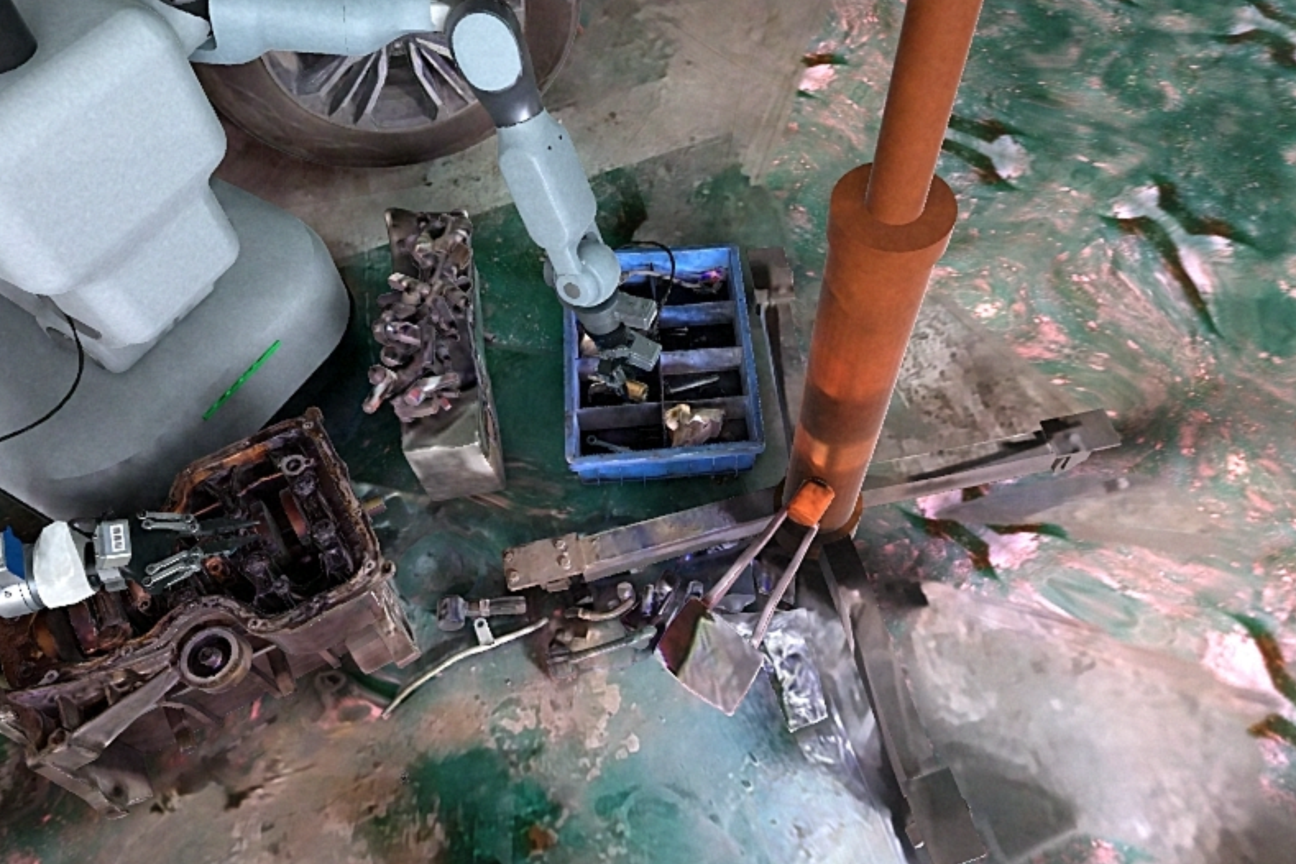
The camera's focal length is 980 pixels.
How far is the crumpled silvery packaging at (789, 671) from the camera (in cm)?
146.2
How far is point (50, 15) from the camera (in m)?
1.033
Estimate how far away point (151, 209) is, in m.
1.140
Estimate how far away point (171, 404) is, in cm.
140.8
